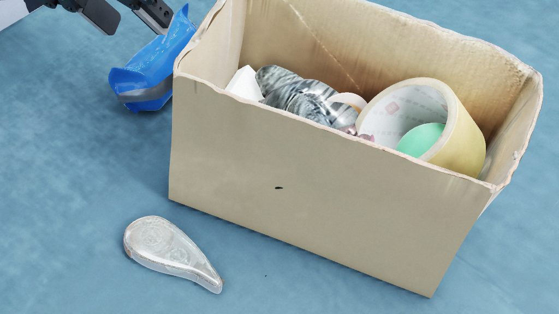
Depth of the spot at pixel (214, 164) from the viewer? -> 59.0 centimeters
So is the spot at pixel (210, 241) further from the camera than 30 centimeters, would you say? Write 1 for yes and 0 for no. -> 1
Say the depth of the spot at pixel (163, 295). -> 60.0 centimeters
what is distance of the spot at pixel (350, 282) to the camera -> 62.3 centimeters
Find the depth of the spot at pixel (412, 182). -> 51.7 centimeters
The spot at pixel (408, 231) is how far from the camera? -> 56.2 centimeters
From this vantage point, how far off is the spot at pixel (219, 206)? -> 62.9 centimeters
